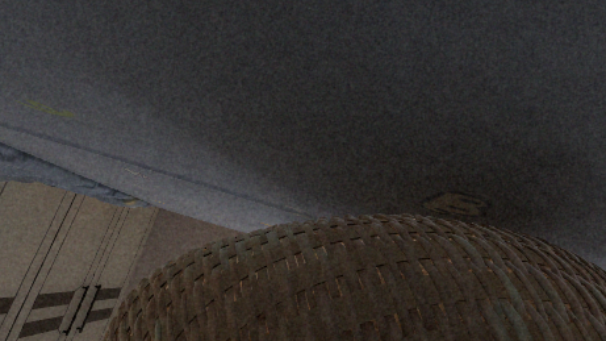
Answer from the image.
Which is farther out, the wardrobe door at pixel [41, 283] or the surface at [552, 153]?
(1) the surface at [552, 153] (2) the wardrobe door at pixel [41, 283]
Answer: (2) the wardrobe door at pixel [41, 283]
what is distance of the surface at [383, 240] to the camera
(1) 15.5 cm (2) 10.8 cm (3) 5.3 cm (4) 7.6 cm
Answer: (2) 10.8 cm
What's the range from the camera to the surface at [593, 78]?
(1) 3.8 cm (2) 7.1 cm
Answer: (2) 7.1 cm
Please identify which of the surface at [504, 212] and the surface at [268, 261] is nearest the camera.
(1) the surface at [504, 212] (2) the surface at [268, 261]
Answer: (2) the surface at [268, 261]
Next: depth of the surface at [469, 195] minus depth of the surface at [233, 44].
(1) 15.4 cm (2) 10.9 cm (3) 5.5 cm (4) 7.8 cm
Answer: (3) 5.5 cm
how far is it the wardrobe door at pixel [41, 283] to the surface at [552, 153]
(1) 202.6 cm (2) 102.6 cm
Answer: (1) 202.6 cm
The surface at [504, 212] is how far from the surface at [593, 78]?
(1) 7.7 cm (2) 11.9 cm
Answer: (2) 11.9 cm
